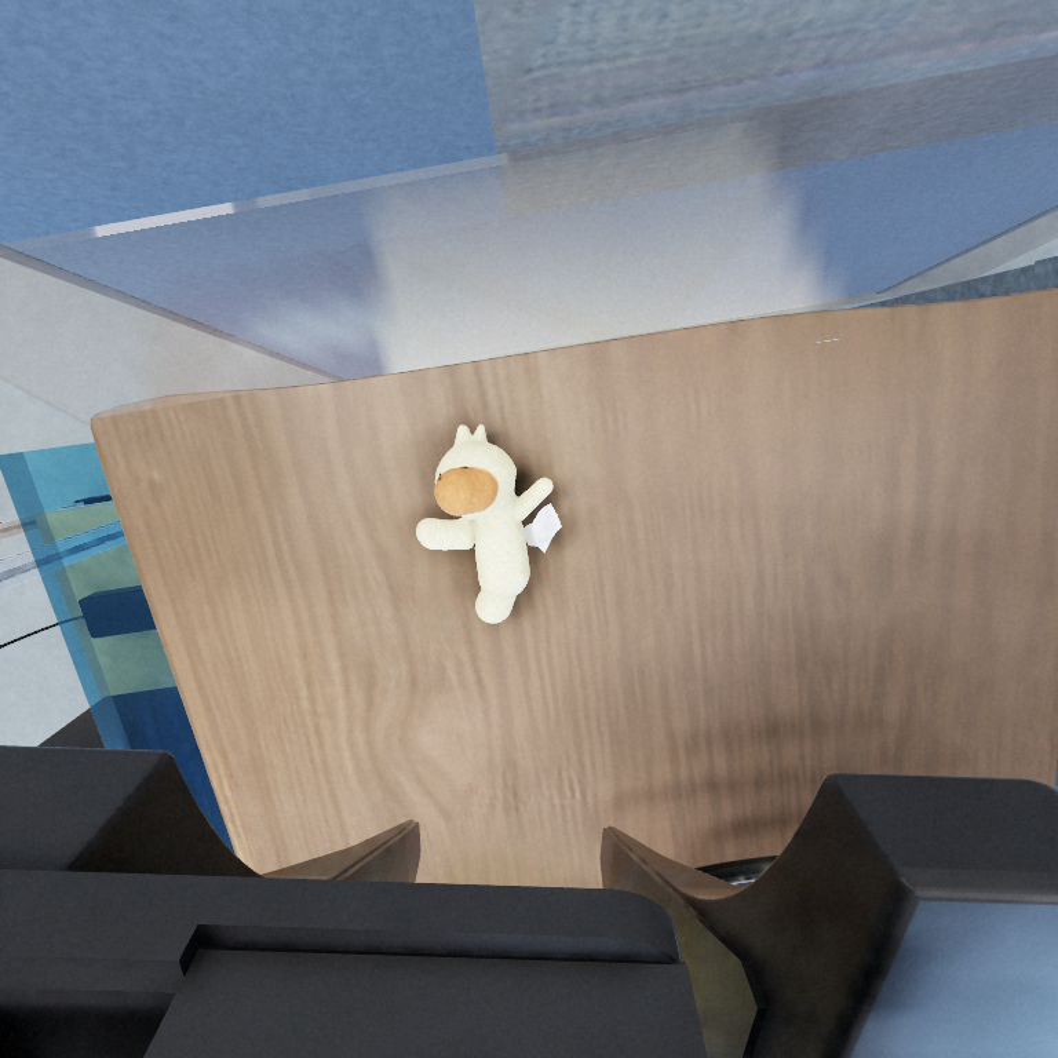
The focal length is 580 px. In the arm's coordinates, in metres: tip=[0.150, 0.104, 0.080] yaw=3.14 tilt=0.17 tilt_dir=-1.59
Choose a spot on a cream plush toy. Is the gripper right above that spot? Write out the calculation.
Cream plush toy: at (484, 471)
Going straight down, the gripper lands at: (519, 644)
Offset right in the picture ≈ -0.015 m
Offset up in the picture ≈ 0.080 m
Picture right, in the arm's axes = (cos(yaw), sin(yaw)) = (cos(3.14), sin(3.14)) = (-1.000, 0.002)
Picture up, in the arm's axes = (-sin(yaw), cos(yaw)) = (-0.002, -1.000)
Move = offset right × picture right + offset up × picture up = -0.015 × (-1.000, 0.002) + 0.080 × (-0.002, -1.000) = (0.015, -0.080) m
New position = tip + move = (0.150, 0.104) + (0.015, -0.080) = (0.165, 0.024) m
Length of the move = √(0.015² + (-0.080)²) = 0.081 m
Lined up (within 0.02 m)? 0.081 ≥ 0.02, so no
